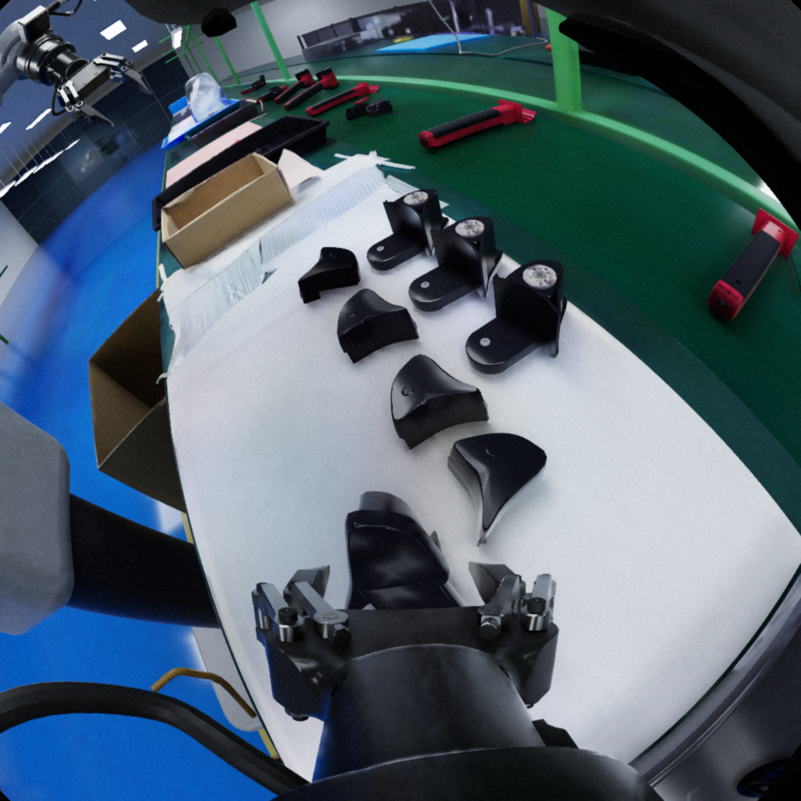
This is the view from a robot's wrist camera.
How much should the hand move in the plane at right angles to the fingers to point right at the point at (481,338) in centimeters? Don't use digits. Right: seven centimetres / up: sixteen centimetres.
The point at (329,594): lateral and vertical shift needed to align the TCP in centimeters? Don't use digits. Left: five centimetres / down: three centimetres.
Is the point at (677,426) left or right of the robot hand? Right.
